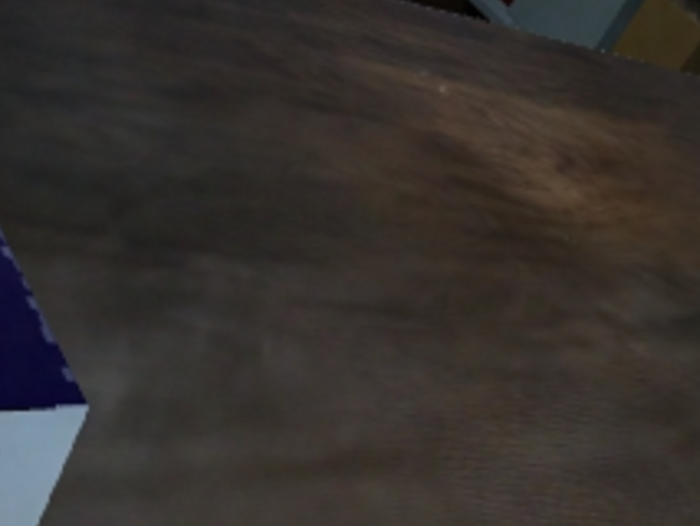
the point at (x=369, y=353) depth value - 355 mm
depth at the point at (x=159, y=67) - 441 mm
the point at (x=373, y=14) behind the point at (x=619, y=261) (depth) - 104 mm
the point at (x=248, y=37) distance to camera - 502 mm
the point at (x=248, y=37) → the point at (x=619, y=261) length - 187 mm
